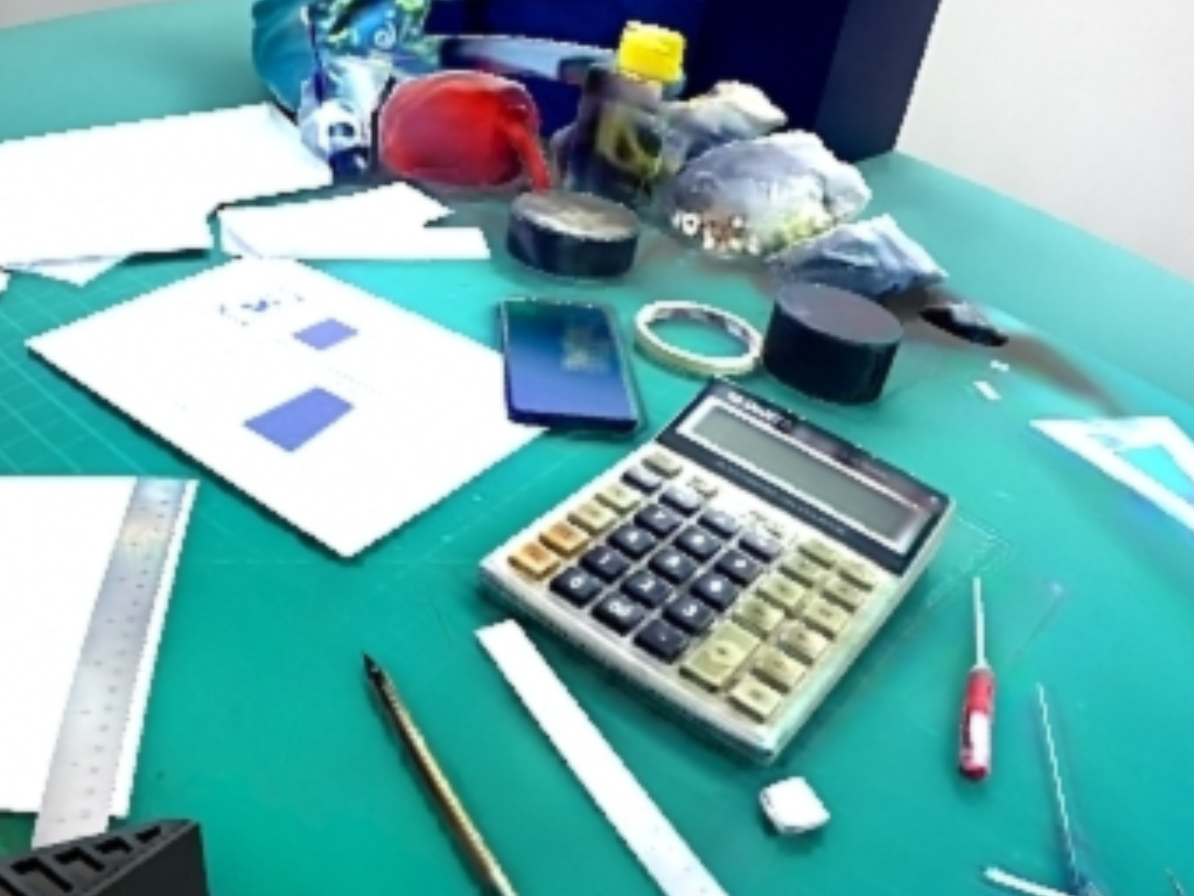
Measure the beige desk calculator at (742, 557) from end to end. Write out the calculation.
Physical size: about 15.7 cm
Opposite edges: (610, 469), (868, 641)
Apparent size = sqrt((868 - 610)^2 + (641 - 469)^2) = 310 px
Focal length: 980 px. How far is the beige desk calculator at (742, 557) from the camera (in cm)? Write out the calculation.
Depth = focal length * physical size / apparent size = 980 * 15.7 / 310 = 49.6 cm
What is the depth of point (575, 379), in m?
0.580
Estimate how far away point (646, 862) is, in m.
0.338
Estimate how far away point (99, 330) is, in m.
0.531
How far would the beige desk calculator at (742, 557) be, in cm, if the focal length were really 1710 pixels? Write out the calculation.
Depth = focal length * physical size / apparent size = 1710 * 15.7 / 310 = 86.6 cm
